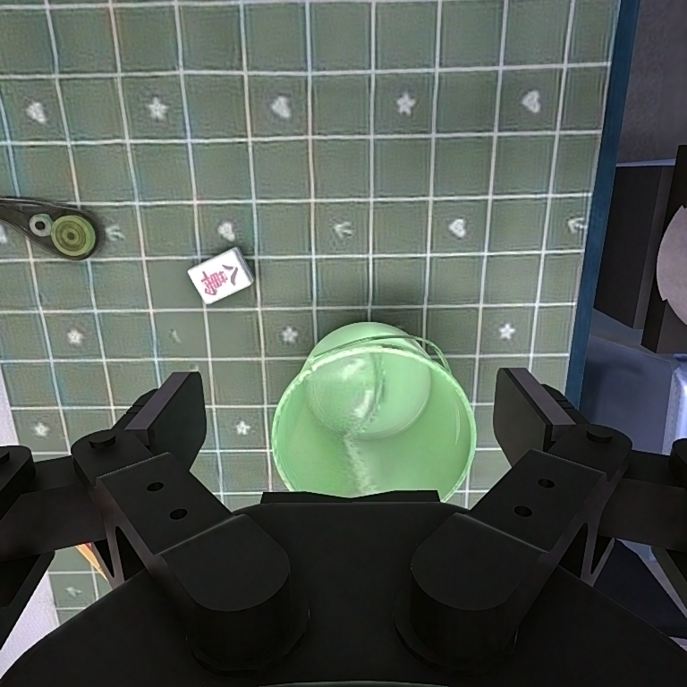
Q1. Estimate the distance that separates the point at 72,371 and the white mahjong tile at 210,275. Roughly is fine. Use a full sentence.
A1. The distance separating the point at 72,371 and the white mahjong tile at 210,275 is roughly 17 centimeters.

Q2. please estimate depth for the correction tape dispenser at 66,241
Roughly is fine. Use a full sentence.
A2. The correction tape dispenser at 66,241 lies at roughly 42 centimeters from the camera.

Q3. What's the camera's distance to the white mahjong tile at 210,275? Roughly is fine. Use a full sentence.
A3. From the lens, the white mahjong tile at 210,275 is about 43 centimeters away.

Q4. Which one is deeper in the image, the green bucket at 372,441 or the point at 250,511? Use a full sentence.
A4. Comparing the point at 250,511 with the green bucket at 372,441, the object at greater depth is the green bucket at 372,441.

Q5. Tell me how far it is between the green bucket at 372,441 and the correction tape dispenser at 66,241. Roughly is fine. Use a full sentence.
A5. From the green bucket at 372,441 to the correction tape dispenser at 66,241 it is 32 centimeters.

